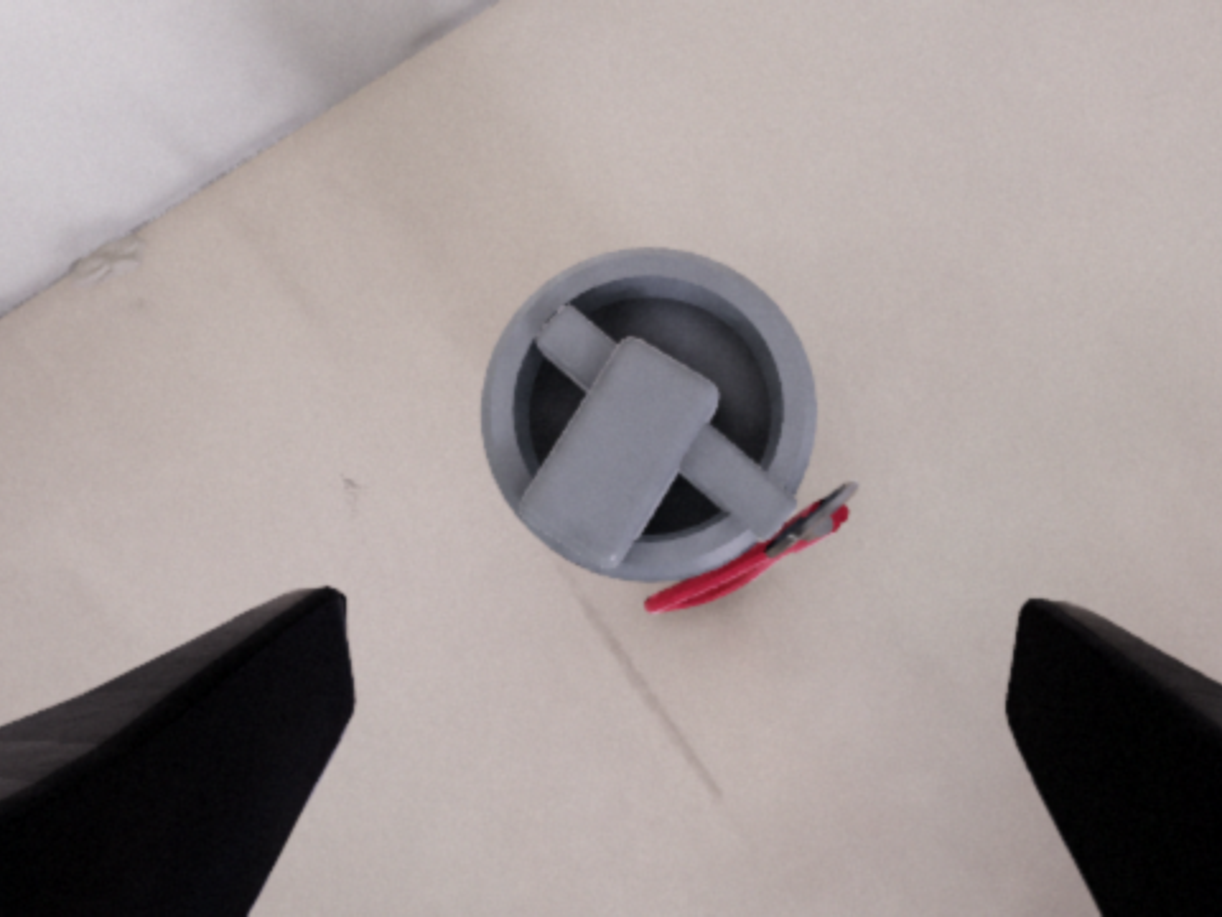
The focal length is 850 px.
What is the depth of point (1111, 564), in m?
0.327
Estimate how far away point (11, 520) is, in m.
0.329
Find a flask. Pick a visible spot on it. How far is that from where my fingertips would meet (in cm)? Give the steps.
Where the fingertips would meet: at (694, 665), depth ≈ 12.2 cm
Flask: at (709, 444), depth ≈ 18.8 cm
Forward = object depth − fingertip depth = 18.8 − 12.2 = 6.6 cm
Right of the fingertips ≈ 0.4 cm
Down from the fingertips ≈ -3.3 cm
Total distance = √(forward² + right² + down²) = √(6.6² + 0.4² + (-3.3)²) = 7.4 cm
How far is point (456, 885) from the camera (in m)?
0.312
